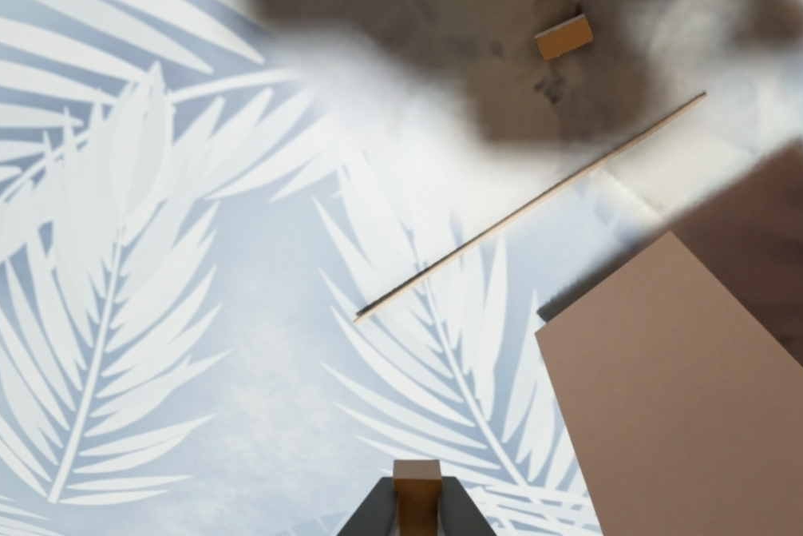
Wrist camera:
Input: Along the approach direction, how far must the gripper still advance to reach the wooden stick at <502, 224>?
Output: The wooden stick at <502, 224>: 6.1in.
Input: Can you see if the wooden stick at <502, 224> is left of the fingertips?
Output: No.
